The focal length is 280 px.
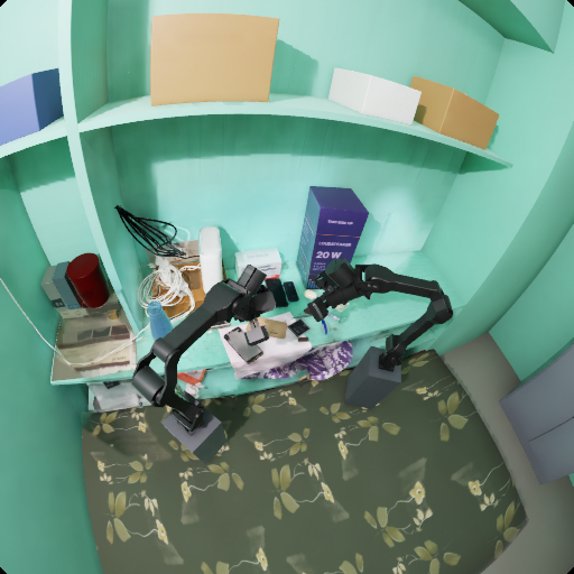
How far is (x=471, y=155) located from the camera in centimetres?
110.5

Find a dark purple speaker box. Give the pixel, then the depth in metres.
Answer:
(343, 215), 0.971 metres

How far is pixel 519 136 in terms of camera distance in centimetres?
80.8

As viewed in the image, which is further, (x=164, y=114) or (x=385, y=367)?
(x=385, y=367)

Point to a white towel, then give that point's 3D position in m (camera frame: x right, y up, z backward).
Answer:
(284, 351), at (-0.010, -0.238, -1.003)

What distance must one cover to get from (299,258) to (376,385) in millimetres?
660

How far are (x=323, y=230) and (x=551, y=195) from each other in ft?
3.856

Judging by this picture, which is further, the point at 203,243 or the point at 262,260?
the point at 262,260

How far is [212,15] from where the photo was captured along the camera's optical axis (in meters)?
0.365

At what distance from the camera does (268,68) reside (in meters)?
0.500

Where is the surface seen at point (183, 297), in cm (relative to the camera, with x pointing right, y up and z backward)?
(-39.7, -4.1, -100.8)

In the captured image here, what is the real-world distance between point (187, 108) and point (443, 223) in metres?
1.459

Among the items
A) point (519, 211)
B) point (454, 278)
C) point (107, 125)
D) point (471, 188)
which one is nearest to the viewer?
point (107, 125)

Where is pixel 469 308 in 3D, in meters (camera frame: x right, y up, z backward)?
(1.096, -0.131, -1.411)

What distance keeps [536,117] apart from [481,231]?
2.188 feet

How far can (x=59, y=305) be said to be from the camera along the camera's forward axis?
2.855 ft

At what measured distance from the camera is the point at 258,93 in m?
0.541

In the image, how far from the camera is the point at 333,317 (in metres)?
1.141

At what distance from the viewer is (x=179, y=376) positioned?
1174mm

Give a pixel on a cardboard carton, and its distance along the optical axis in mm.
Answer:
[177, 49], 403 mm
